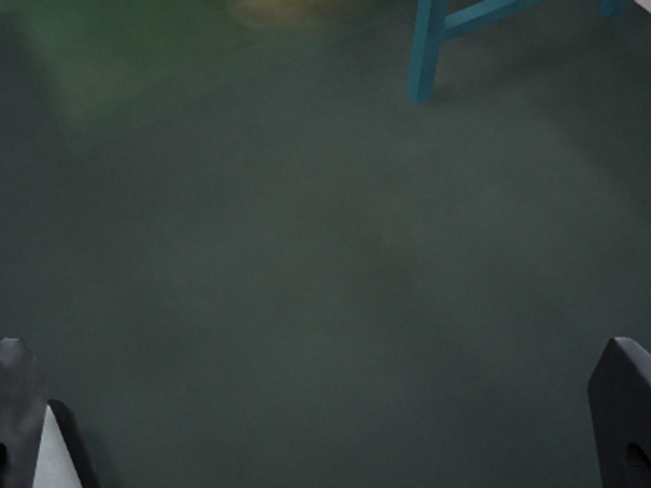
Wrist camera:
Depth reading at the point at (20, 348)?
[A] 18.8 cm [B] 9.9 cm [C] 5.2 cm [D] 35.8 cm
B
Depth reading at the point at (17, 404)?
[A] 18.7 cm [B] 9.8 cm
B
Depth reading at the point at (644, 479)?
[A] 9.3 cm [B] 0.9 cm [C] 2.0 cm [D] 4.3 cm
A
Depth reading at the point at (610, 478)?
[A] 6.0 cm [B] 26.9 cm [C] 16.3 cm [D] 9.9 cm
D
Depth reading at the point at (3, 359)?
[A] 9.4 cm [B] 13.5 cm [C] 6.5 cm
A
